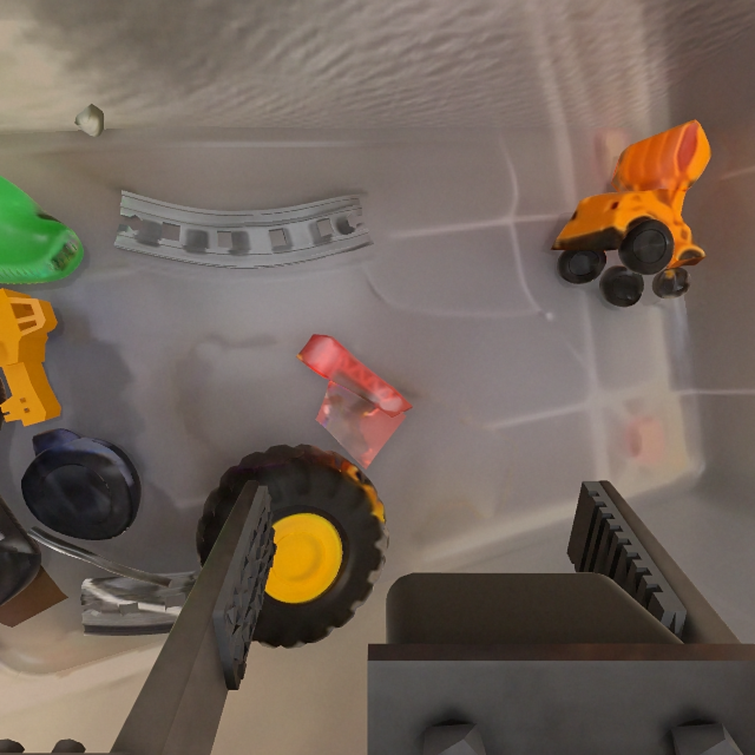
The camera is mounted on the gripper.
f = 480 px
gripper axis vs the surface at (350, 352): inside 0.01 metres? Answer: no
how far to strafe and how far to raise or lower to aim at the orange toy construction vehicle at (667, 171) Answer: right by 0.142 metres, then up by 0.080 metres
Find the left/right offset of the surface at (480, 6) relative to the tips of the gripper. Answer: right by 0.025 metres
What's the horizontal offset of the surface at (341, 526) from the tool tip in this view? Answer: left by 0.029 metres
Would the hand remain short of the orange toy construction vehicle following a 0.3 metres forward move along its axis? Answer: no
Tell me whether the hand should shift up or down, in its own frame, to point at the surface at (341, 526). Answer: down
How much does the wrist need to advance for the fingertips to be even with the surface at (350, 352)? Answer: about 0.126 metres
